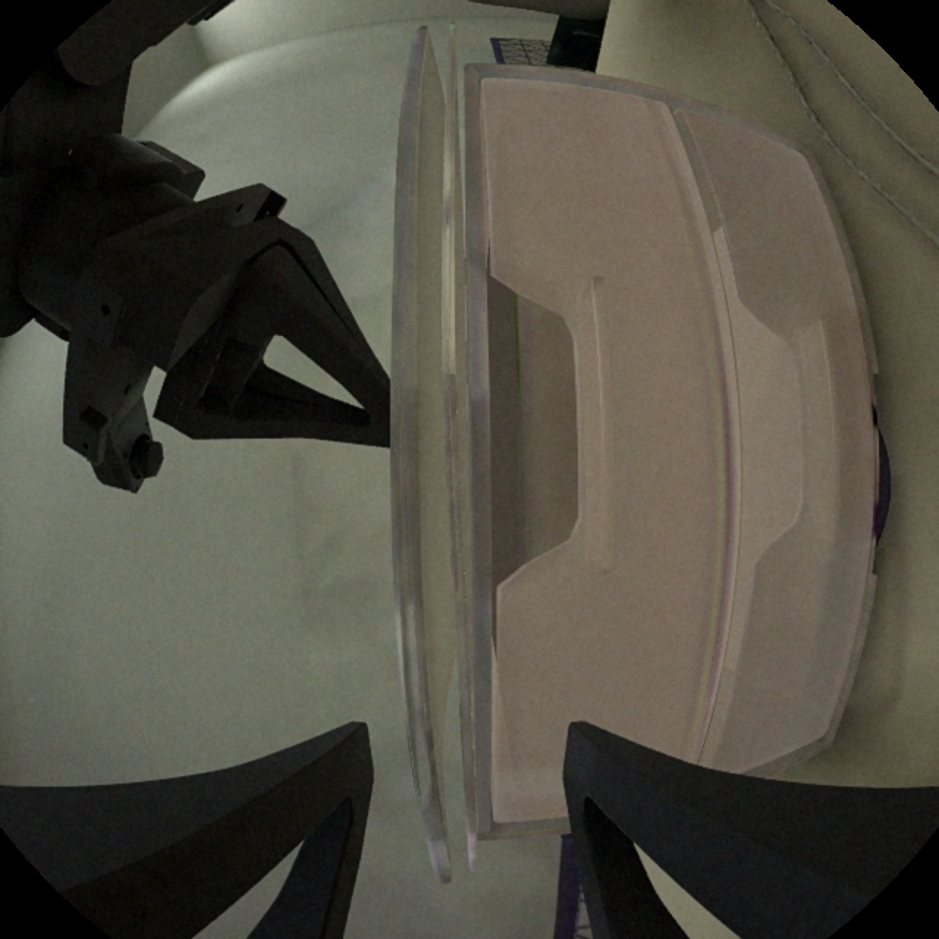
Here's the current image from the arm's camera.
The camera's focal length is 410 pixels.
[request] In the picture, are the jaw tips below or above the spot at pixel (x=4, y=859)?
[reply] above
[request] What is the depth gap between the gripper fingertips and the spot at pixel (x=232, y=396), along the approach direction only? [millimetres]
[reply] 53 mm
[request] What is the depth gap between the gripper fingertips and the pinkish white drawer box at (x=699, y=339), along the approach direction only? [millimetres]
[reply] 18 mm
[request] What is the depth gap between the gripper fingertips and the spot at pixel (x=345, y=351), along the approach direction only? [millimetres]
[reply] 49 mm
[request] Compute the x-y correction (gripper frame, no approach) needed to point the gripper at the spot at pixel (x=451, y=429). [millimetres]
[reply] left by 3 mm, then up by 58 mm
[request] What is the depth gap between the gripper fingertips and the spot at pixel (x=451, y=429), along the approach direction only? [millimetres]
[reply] 7 mm
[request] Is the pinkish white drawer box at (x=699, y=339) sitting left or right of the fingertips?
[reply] right
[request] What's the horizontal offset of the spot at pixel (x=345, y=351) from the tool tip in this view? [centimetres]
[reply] left by 3.6 cm
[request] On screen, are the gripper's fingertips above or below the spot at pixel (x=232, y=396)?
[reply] below
